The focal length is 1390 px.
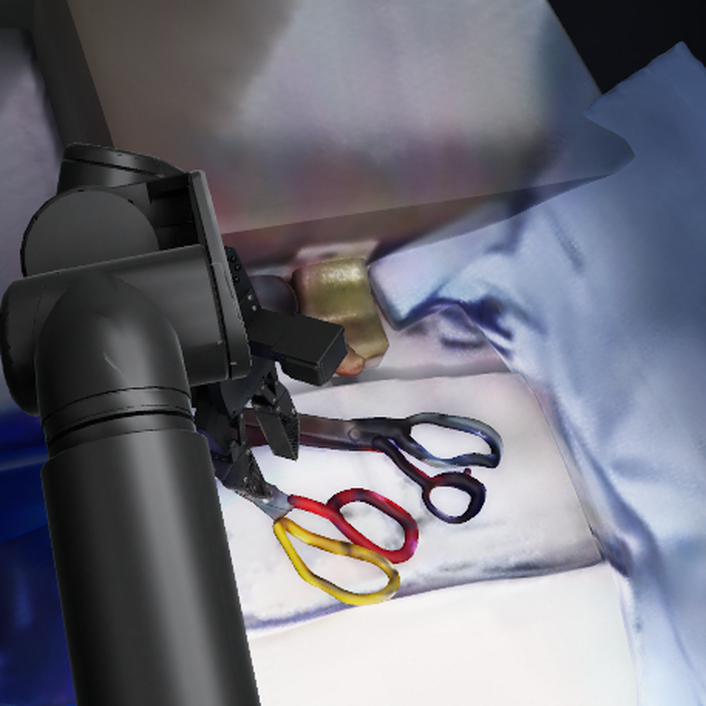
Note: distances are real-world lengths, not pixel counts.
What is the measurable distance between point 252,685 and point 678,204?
947 millimetres

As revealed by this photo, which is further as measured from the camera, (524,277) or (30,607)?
(30,607)

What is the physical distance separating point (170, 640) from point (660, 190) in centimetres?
97.5

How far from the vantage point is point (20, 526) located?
1532mm

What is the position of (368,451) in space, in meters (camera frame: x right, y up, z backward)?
(0.014, -0.095, -1.339)

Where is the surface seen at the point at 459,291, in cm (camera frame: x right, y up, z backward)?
(11.0, 6.4, -144.2)

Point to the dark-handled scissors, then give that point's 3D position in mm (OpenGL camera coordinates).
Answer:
(380, 427), at (26, -71, -1340)

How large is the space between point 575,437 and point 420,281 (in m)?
0.221

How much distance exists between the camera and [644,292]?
1.416 meters

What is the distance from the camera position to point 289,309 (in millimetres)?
1369

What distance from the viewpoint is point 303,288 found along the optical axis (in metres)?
1.383

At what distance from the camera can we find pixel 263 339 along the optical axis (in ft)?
3.496

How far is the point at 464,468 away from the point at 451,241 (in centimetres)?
24.6

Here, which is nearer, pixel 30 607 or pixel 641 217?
pixel 641 217

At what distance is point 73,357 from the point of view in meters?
0.672

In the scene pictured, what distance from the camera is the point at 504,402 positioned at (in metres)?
1.407

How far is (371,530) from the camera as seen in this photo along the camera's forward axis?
1294 mm

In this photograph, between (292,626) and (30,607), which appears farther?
(30,607)
